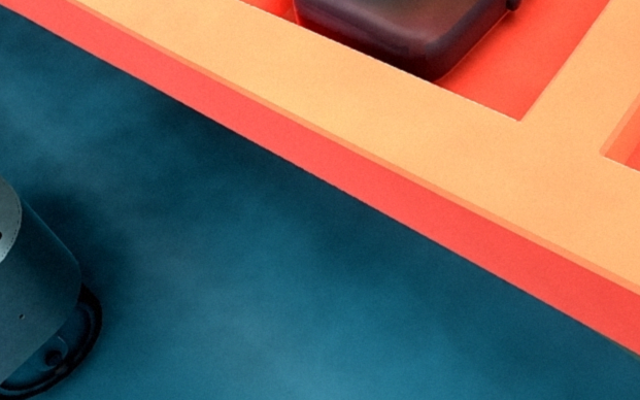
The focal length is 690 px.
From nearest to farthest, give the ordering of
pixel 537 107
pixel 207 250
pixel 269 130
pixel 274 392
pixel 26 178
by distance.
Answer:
pixel 537 107, pixel 269 130, pixel 274 392, pixel 207 250, pixel 26 178

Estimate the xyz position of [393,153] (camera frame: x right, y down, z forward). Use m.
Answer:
(0.012, -0.008, 0.117)

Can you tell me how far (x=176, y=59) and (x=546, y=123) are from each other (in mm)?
72

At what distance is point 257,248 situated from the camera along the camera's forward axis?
1032 millimetres

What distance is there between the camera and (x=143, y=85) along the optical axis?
4.126 feet

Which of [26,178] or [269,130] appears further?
[26,178]

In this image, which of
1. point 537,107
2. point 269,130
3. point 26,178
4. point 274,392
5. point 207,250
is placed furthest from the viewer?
point 26,178

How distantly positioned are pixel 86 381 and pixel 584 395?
65.5 centimetres

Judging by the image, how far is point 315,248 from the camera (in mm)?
1018

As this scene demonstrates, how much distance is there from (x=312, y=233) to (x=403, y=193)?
0.913 m

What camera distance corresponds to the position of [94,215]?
3.638 ft

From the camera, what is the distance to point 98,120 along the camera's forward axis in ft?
4.018

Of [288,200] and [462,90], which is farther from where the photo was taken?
[288,200]

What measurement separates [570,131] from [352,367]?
831 millimetres

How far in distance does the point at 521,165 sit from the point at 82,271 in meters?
1.027

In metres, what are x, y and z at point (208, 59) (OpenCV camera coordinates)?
(-0.022, -0.028, 0.136)

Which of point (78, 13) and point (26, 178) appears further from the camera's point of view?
point (26, 178)

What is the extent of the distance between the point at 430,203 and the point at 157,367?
0.897m

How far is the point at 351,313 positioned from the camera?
0.954 metres

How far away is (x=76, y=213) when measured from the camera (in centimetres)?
111.6

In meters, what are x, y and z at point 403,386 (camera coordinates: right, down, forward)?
(0.107, 0.238, 0.889)

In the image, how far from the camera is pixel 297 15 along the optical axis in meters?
0.146

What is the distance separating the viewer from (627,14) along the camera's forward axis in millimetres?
126
